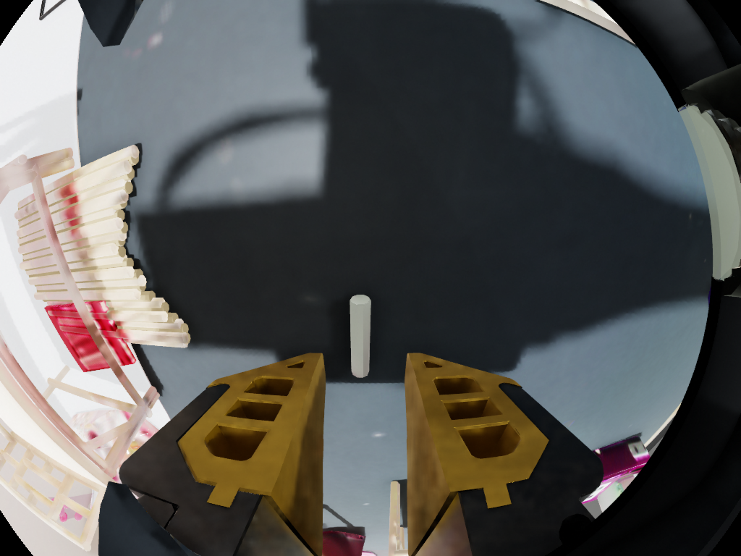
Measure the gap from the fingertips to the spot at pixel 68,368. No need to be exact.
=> The spot at pixel 68,368 is 23 cm away.
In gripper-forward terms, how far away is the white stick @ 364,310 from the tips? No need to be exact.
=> About 1 cm.
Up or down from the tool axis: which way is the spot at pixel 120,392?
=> Move down.
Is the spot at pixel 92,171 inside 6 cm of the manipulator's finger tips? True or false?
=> False
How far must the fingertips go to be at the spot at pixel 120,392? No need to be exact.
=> The gap is 18 cm.
